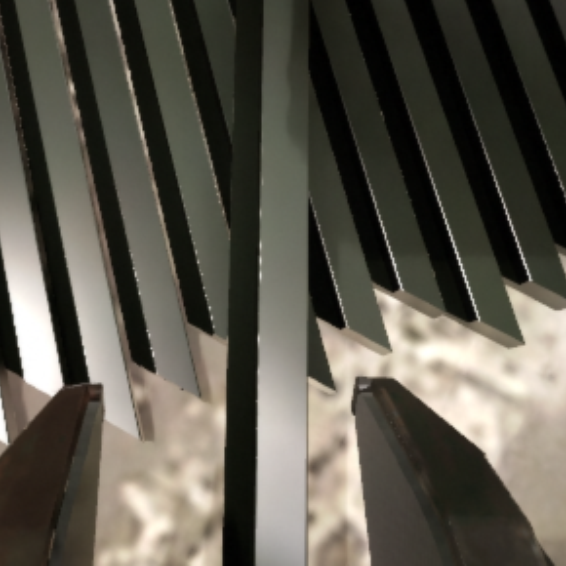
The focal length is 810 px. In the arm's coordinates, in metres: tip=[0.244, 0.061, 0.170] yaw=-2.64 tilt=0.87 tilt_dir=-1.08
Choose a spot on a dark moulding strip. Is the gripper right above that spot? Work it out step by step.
Dark moulding strip: at (272, 444)
Where the gripper would land: (216, 404)
Gap right in the picture: about 0.007 m
Gap up in the picture: about -0.007 m
Picture right, in the arm's axes = (cos(yaw), sin(yaw)) = (cos(-2.64), sin(-2.64)) = (-0.877, -0.481)
Picture up, in the arm's axes = (-sin(yaw), cos(yaw)) = (0.481, -0.877)
Move = gap right * picture right + gap up * picture up = 0.007 * (-0.877, -0.481) + (-0.007) * (0.481, -0.877) = (-0.010, 0.003) m
Target = tip + move = (0.244, 0.061) + (-0.010, 0.003) = (0.234, 0.064) m
Distance to move = sqrt((-0.010)^2 + 0.003^2) = 0.010 m
Lined up (within 0.02 m)? 0.010 < 0.02, so yes
